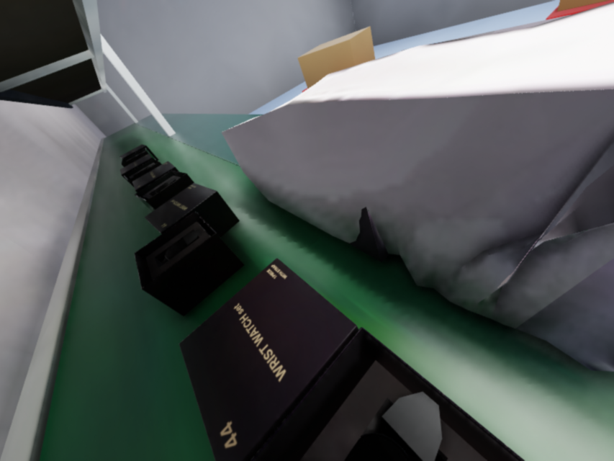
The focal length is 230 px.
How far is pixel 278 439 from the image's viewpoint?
12.3cm

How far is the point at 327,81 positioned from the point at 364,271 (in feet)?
0.580

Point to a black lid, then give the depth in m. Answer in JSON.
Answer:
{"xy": [253, 356], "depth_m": 0.152}

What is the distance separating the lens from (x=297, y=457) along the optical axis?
0.477ft

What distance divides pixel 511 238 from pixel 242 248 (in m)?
0.316

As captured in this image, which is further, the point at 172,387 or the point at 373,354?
the point at 172,387

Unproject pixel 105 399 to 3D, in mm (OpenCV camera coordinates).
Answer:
(-207, 175, 259)

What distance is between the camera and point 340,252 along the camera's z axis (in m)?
0.277

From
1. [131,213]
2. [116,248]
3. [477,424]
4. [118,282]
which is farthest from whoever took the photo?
[131,213]

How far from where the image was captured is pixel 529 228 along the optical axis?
0.355ft

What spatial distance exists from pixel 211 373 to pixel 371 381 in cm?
10.1

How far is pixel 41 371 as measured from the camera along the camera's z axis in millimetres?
316

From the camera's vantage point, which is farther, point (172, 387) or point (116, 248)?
point (116, 248)

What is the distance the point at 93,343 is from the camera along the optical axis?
0.332 m

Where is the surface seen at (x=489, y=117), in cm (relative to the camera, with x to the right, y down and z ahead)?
(7.6, -4.7, 9.1)

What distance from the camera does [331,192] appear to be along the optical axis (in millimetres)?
210

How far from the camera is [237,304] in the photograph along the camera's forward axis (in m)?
0.189

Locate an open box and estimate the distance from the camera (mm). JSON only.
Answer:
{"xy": [196, 282], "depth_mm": 293}

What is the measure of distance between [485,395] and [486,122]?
165mm
